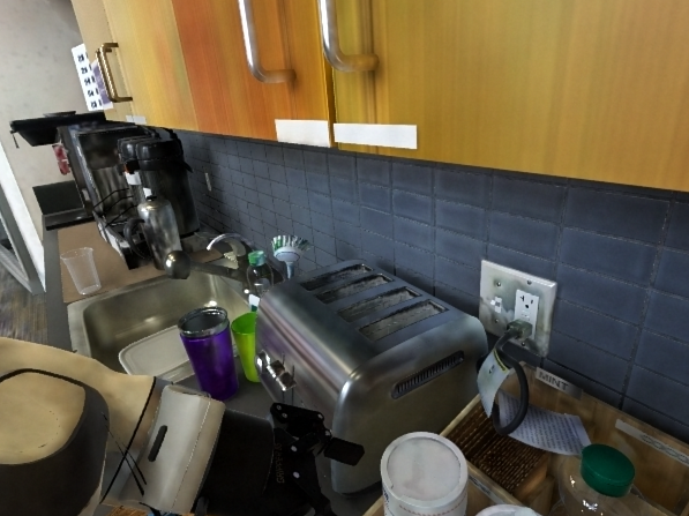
Operator: Could you work out the distance between the wall socket at (497,281) and the point at (562,159), in millimeters? Answer in a sentence.
Robot: The actual distance between the wall socket at (497,281) and the point at (562,159) is close to 437 millimeters.
Operator: What's the depth to the cabinet door at (145,30), in millimeters? Tell me briefly.
Robot: The cabinet door at (145,30) sits 589 millimeters from the camera.
Operator: Along the camera's viewing axis, how much farther is the point at (180,307) than the point at (145,462), in millimeters? Answer in a sentence.
Robot: From the camera, the point at (180,307) is more distant than the point at (145,462) by 1036 millimeters.
Operator: Are the camera and the wall socket at (497,281) separated by more than 200 millimeters?
Robot: Yes
Operator: How far away does the point at (501,245) sit from the point where this was shot, in millimeters? Answer in a sentence.
Robot: Along the camera's viewing axis, the point at (501,245) is 561 millimeters out.
Operator: checking depth order, the point at (569,62) or the point at (494,247) nearer the camera? Answer in a sentence.
Robot: Comparing the point at (569,62) with the point at (494,247), the nearer to the camera is the point at (569,62).
